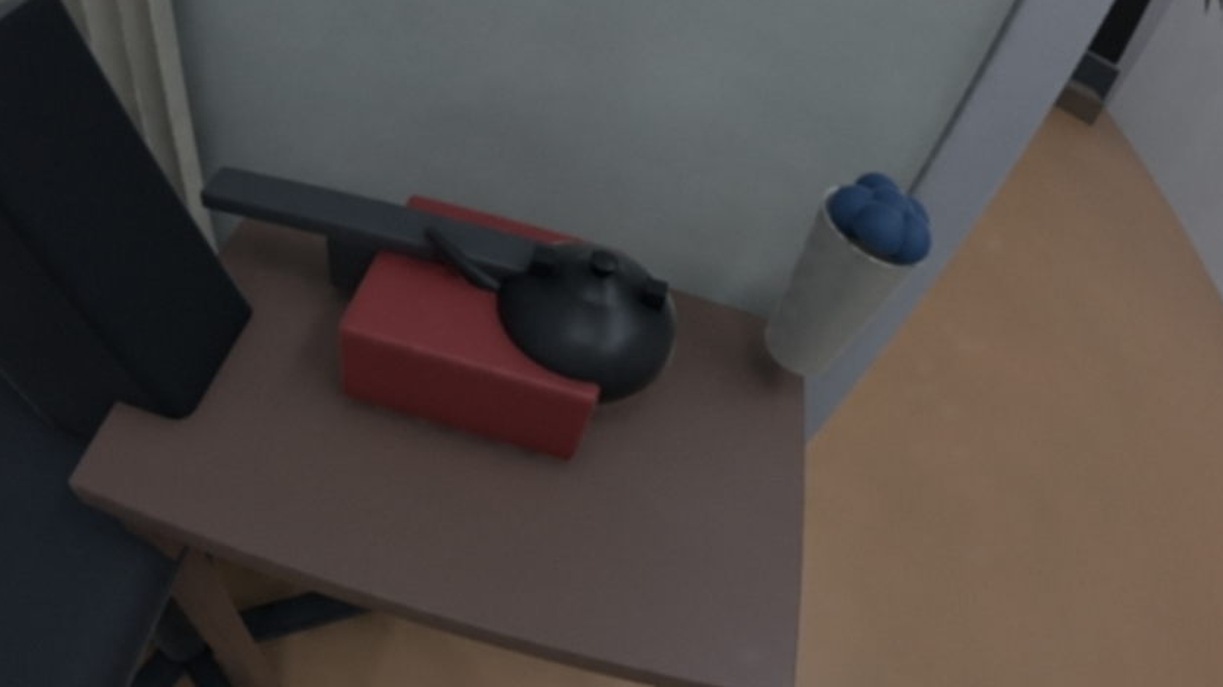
The red box has a width of 79 millimetres.
The red box sits 384 millimetres from the camera.
